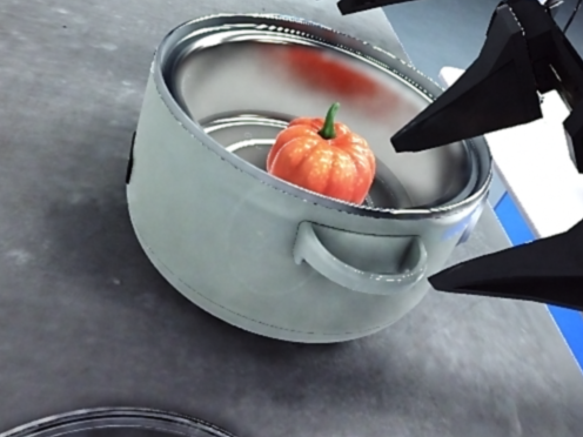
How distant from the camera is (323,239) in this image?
0.28 meters

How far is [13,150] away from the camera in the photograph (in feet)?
1.38

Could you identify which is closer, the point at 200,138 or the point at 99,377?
the point at 200,138

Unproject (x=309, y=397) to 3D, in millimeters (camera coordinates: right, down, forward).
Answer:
(12, 114, 339)

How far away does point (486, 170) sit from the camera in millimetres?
347

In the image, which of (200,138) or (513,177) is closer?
(200,138)

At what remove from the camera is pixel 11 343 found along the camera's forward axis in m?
0.31

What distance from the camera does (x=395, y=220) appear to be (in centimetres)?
27.7

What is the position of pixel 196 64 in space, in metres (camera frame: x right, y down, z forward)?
(-0.068, -0.111, 0.375)

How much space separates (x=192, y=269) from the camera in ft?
1.04

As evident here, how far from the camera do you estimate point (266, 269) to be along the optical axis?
0.972 feet

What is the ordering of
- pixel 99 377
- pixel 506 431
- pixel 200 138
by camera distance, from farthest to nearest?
pixel 506 431
pixel 99 377
pixel 200 138

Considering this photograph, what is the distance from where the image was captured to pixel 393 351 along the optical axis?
0.39m

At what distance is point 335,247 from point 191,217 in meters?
0.08

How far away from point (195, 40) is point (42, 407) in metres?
0.25

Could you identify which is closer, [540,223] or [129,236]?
[129,236]

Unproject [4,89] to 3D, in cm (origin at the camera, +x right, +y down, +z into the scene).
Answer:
(-25.8, -11.6, 47.2)

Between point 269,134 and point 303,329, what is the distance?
0.653ft

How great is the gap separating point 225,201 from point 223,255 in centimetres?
3.5

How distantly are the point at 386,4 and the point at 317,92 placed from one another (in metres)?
0.10

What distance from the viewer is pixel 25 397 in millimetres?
288

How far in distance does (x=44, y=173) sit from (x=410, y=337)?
310mm

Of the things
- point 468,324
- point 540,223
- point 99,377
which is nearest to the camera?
point 99,377
